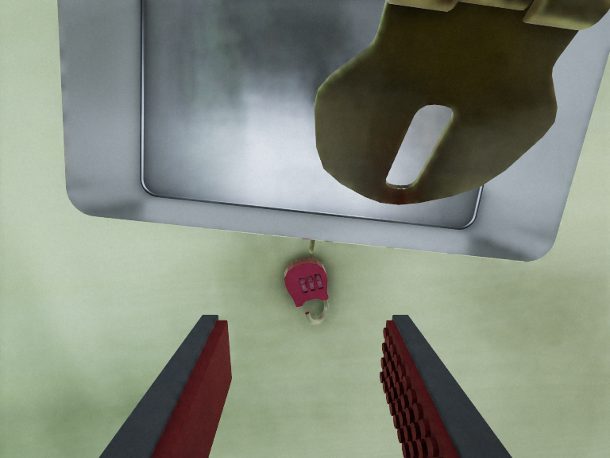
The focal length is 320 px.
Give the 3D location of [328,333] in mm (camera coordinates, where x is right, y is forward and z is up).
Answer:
(18, 252, -82)

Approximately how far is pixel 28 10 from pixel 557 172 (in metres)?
0.32

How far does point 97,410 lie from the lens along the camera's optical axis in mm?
262

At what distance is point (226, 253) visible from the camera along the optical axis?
0.774ft

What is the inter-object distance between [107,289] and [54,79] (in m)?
0.15

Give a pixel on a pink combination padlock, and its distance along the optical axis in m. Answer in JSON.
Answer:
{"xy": [300, 274], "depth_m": 0.227}

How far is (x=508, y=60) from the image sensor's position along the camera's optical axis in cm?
2.8

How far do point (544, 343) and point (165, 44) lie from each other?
35.6cm

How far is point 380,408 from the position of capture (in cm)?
26.8

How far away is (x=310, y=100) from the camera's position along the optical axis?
0.21 m

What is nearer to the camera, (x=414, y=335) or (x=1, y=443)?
(x=414, y=335)

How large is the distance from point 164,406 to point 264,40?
0.685 ft

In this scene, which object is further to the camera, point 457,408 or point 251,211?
point 251,211

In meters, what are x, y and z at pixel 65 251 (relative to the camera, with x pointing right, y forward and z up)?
(-0.174, 0.233, -0.016)

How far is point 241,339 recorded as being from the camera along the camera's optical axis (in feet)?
0.82

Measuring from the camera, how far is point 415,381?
0.07 metres

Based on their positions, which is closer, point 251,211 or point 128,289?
point 251,211

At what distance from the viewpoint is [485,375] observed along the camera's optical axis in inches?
10.38
